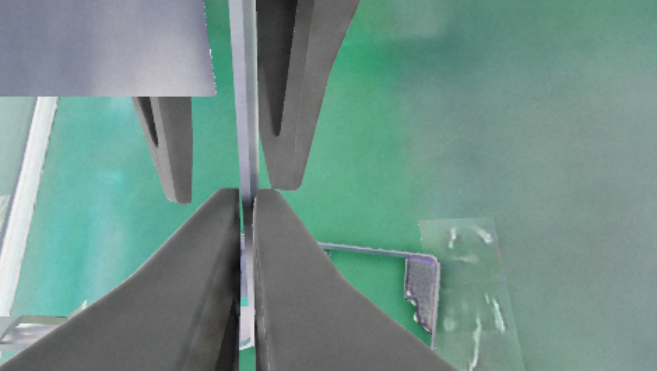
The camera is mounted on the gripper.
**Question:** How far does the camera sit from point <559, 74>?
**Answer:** approx. 503 mm

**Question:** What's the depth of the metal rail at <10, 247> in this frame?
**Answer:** approx. 466 mm

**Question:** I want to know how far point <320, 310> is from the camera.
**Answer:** approx. 48 mm

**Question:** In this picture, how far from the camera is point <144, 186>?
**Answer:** approx. 485 mm

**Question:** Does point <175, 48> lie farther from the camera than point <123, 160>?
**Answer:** no

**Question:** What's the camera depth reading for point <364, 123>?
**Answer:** approx. 496 mm

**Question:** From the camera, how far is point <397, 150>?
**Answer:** approx. 480 mm

